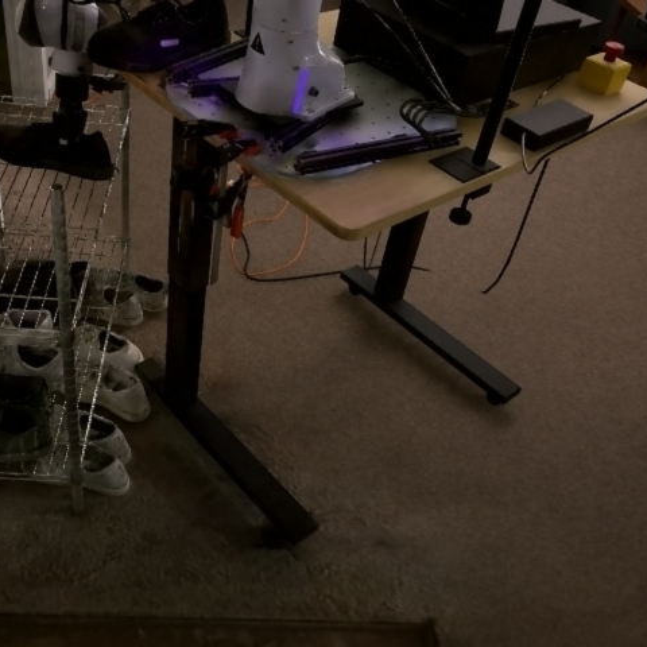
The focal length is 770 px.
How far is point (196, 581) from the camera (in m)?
1.69
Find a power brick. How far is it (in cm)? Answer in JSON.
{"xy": [549, 123], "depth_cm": 140.7}
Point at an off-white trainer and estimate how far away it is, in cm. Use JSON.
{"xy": [126, 401], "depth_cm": 198.3}
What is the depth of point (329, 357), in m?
2.28
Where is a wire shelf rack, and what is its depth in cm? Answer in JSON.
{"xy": [68, 351], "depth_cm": 143.9}
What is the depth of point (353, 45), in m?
1.59
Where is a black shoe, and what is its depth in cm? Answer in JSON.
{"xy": [45, 144], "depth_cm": 176.9}
